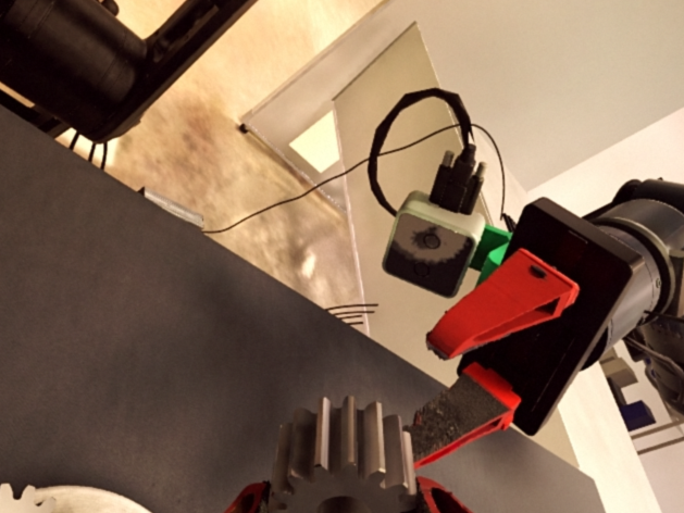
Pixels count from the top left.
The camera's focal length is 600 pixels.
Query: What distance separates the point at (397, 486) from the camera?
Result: 160 millimetres
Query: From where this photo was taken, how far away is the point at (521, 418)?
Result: 290 millimetres
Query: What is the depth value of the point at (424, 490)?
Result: 166 millimetres
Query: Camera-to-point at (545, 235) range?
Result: 248 millimetres
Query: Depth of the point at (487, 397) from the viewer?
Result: 271 millimetres
